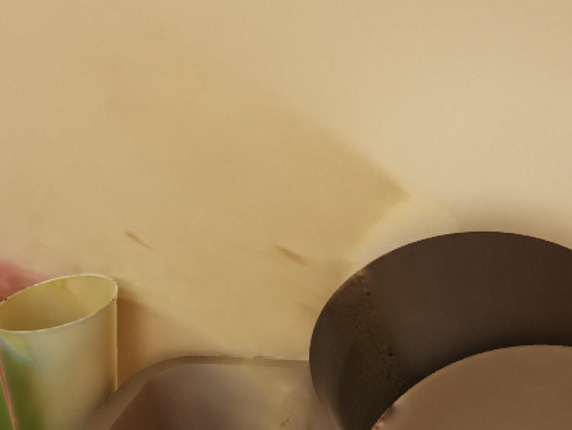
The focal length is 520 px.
When you look at this picture and think about how far things are from the camera, which would you say is nearer, point (69, 400) or point (515, 371)? Tell me briefly.
Looks like point (515, 371).
Could you estimate how far point (402, 371) is from the camera? Tell me briefly.
30.3 cm.
Let me know the depth of point (464, 424). Answer in a sentence.
I'd estimate 27.4 cm.
Estimate the camera's range to point (456, 237). Answer in a sentence.
The camera is 31.5 cm from point (456, 237).
How far off is point (523, 418) from whoever took this picture? Tell me briefly.
Somewhere near 27.0 cm.
How far away does point (526, 258) sit from the point where this was shot? Tell me briefly.
About 30.1 cm.
